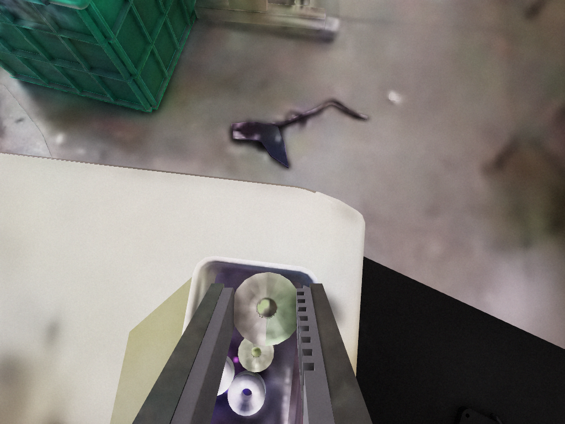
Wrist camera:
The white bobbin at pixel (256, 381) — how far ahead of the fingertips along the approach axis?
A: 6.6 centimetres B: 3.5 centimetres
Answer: A
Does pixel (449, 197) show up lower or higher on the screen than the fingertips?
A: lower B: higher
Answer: B
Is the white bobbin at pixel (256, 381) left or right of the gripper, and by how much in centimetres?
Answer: 1.0 centimetres to the left
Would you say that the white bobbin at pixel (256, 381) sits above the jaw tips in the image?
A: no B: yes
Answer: A
